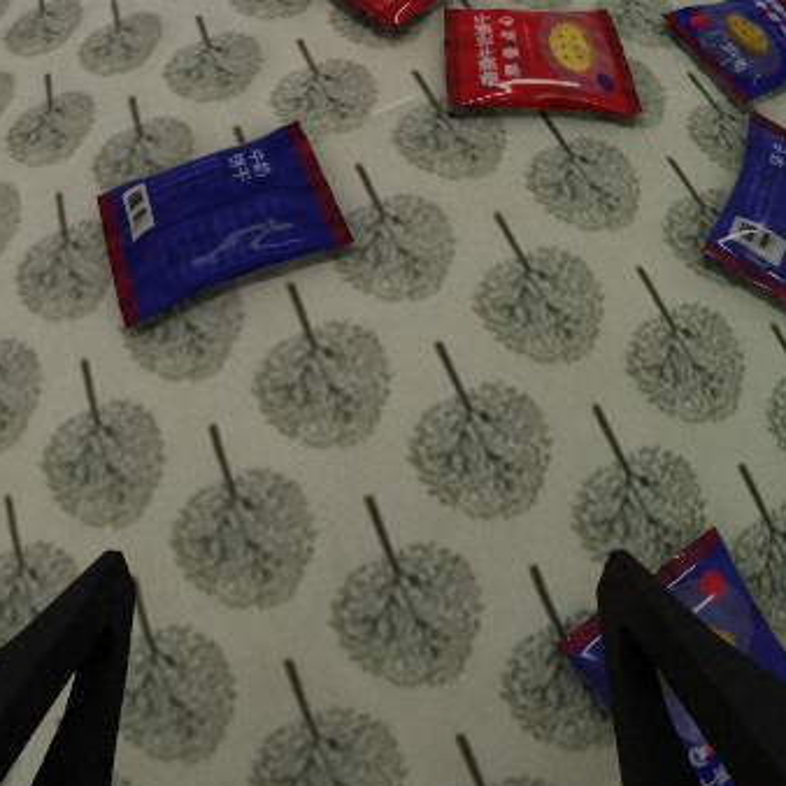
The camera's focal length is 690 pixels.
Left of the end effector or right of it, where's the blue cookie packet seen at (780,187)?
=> Right.
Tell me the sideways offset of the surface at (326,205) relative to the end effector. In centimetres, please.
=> Left: 1.5 cm.
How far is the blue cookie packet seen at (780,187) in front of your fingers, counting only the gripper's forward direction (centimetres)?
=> About 17.2 cm.
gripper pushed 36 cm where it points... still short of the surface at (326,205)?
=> Nope.
